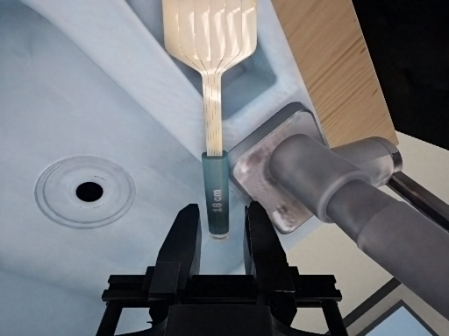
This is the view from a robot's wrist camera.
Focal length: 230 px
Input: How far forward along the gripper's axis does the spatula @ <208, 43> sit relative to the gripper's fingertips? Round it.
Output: About 0.02m.
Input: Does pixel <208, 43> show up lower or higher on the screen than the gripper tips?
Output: Pixel <208, 43> is higher in the camera image.
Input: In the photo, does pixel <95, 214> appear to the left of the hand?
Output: Yes.
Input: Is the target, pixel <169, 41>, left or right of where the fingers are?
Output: Left for pixel <169, 41>.
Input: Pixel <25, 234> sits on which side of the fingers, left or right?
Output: Left, I think.
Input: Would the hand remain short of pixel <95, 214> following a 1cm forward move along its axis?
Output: Yes.
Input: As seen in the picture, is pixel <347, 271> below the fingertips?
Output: Yes.
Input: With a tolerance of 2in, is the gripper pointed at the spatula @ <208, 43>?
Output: No.
